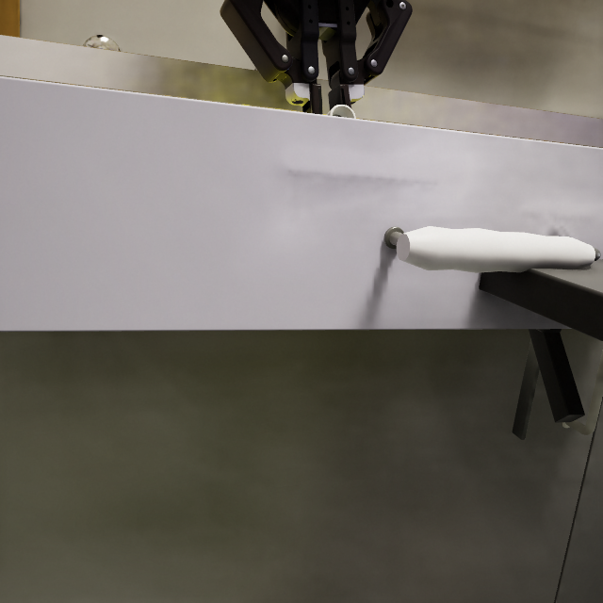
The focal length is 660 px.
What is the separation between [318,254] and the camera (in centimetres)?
40.2

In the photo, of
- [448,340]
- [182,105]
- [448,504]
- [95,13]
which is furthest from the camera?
[95,13]

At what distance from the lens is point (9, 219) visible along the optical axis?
339mm

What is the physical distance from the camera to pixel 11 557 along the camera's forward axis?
0.557 metres

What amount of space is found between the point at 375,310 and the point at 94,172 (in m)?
0.190

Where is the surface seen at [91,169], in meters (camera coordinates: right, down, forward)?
(-0.109, -0.069, 0.346)

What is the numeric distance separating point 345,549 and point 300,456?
0.414 ft

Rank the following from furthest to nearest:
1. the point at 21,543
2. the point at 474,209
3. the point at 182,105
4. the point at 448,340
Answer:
the point at 448,340
the point at 21,543
the point at 474,209
the point at 182,105

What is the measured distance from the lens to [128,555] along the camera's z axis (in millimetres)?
594

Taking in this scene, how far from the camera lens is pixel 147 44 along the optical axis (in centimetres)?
138.1

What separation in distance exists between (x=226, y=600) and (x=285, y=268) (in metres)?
0.401

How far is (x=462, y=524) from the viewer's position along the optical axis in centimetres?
72.2

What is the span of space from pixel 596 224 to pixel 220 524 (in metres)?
0.415

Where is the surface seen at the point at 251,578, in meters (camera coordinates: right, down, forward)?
(-0.049, 0.271, 0.646)

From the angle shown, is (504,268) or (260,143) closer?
(260,143)

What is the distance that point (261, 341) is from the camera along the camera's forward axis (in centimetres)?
58.2

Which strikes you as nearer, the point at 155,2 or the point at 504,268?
the point at 504,268

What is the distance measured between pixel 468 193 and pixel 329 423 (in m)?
0.286

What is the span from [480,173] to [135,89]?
9.78 inches

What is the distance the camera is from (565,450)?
2.448 feet

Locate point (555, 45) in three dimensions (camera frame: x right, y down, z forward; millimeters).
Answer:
(671, -676, 1749)

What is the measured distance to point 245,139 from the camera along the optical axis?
36.9 cm

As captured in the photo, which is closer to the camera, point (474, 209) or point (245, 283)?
point (245, 283)
